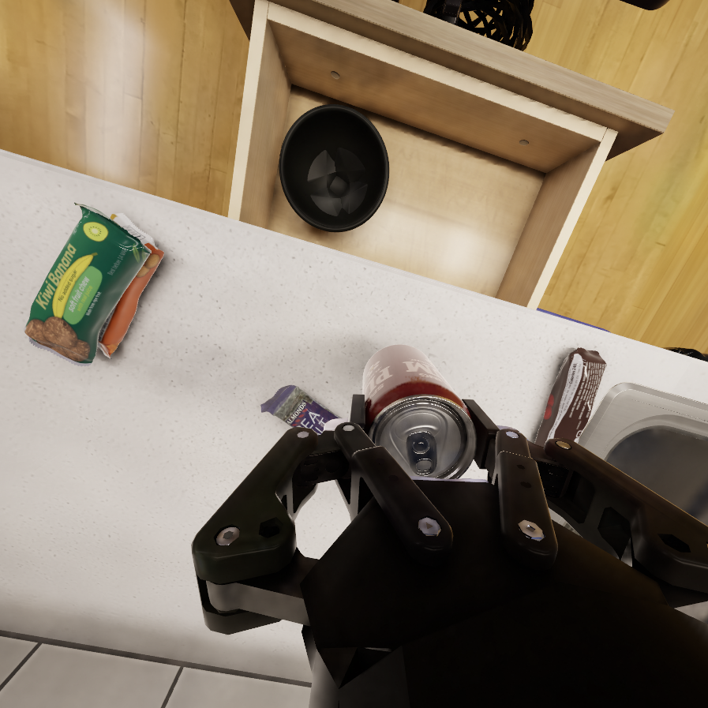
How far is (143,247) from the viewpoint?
0.741ft

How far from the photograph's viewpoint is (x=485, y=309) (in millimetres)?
265

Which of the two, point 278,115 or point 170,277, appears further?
point 278,115

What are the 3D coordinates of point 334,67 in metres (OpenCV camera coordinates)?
(-0.018, -0.296, 0.305)

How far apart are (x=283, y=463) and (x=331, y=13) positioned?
1.224 feet

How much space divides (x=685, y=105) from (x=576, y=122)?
1213 mm

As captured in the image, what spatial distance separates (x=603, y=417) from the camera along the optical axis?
0.283 metres

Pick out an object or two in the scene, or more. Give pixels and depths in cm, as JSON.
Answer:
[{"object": "black bowl", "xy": [327, 141], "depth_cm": 34.7}, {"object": "brown snack bar", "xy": [565, 406], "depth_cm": 26.2}, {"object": "green snack bar", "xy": [58, 314], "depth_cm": 23.5}]

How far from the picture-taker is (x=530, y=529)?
2.58 inches

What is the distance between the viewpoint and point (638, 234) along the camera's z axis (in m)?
0.998

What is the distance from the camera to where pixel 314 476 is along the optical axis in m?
0.113

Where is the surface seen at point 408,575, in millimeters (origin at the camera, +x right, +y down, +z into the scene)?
(13, 50, 60)

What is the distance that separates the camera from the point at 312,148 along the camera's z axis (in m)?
0.349

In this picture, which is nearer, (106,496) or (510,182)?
(106,496)

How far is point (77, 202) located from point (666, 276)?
164.3 centimetres

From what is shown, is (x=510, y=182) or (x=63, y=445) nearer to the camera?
(x=63, y=445)

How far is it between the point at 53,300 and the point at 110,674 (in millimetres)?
530

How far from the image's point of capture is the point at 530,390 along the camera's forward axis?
0.284 m
